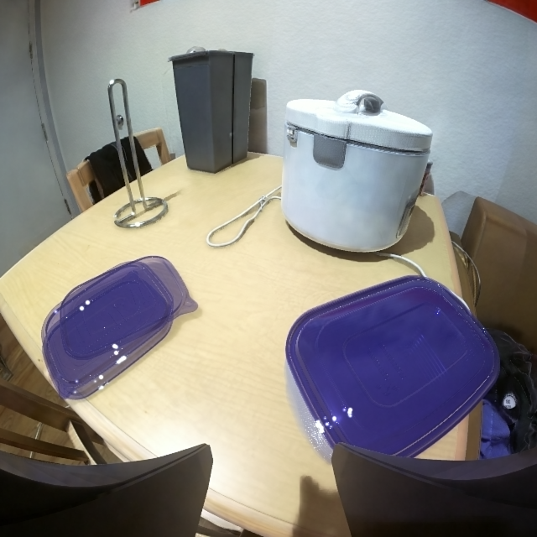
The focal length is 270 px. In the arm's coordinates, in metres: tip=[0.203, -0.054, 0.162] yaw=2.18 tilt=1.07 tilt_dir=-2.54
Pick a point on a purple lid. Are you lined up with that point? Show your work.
Purple lid: at (422, 348)
Where the gripper would land if it went straight down: (266, 476)
Error right in the picture ≈ 0.134 m
Error up in the picture ≈ 0.086 m
Picture right, in the arm's axes = (cos(yaw), sin(yaw)) = (cos(2.18), sin(2.18)) = (-0.572, 0.820)
Picture up, in the arm's axes = (-sin(yaw), cos(yaw)) = (-0.820, -0.572)
Move = error right · picture right + error up · picture up = 0.134 · (-0.572, 0.820) + 0.086 · (-0.820, -0.572) = (-0.147, 0.061) m
Target = tip + move = (0.203, -0.054) + (-0.147, 0.061) = (0.056, 0.007) m
Length of the move = √((-0.147)² + 0.061²) = 0.159 m
Lined up (within 0.02 m)? 0.159 ≥ 0.02, so no
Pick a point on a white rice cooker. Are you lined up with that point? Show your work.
White rice cooker: at (356, 186)
Where the gripper would land if it went straight down: (266, 476)
Error right in the picture ≈ 0.123 m
Error up in the picture ≈ 0.327 m
Picture right, in the arm's axes = (cos(yaw), sin(yaw)) = (cos(2.18), sin(2.18)) = (-0.572, 0.820)
Picture up, in the arm's axes = (-sin(yaw), cos(yaw)) = (-0.820, -0.572)
Move = error right · picture right + error up · picture up = 0.123 · (-0.572, 0.820) + 0.327 · (-0.820, -0.572) = (-0.338, -0.086) m
Target = tip + move = (0.203, -0.054) + (-0.338, -0.086) = (-0.135, -0.140) m
Length of the move = √((-0.338)² + (-0.086)²) = 0.349 m
Lined up (within 0.02 m)? 0.349 ≥ 0.02, so no
